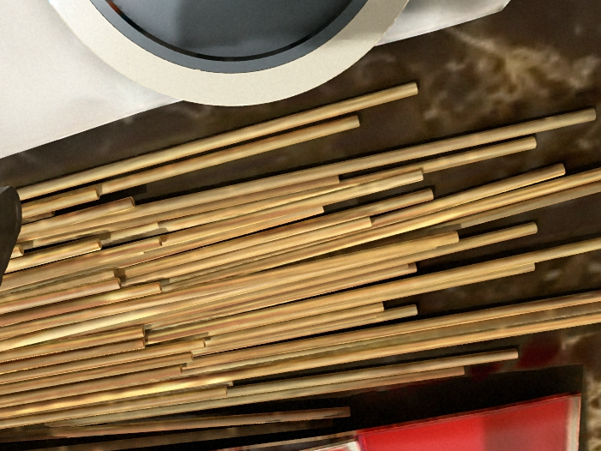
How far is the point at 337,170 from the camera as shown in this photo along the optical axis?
212mm

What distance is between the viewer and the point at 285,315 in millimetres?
234

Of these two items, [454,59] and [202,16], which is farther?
[454,59]

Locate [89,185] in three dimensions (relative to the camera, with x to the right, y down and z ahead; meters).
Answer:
(-0.061, -0.011, 0.215)

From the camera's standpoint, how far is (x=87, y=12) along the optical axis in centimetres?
17.0

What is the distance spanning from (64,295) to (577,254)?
0.157m

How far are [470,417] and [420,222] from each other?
0.071m

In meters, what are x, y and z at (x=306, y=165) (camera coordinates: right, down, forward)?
(0.002, -0.017, 0.215)

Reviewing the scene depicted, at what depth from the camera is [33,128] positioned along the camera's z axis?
19.7 cm

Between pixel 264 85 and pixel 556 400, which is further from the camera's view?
pixel 556 400

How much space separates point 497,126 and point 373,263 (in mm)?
53

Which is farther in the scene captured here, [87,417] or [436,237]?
[87,417]

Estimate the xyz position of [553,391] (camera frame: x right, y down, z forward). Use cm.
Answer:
(8.7, 5.7, 26.1)

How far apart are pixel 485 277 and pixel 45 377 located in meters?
0.143

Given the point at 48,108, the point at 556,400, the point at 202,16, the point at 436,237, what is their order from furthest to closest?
the point at 556,400 → the point at 436,237 → the point at 48,108 → the point at 202,16

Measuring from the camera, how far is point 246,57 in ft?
0.585

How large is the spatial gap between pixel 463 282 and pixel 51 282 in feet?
0.413

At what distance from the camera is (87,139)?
20.9cm

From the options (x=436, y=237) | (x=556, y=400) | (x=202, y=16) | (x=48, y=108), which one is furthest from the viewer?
(x=556, y=400)

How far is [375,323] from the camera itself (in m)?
0.243

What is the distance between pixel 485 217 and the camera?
22.2 cm

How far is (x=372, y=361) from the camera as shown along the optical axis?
0.251 metres

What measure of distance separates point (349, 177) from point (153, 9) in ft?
0.246
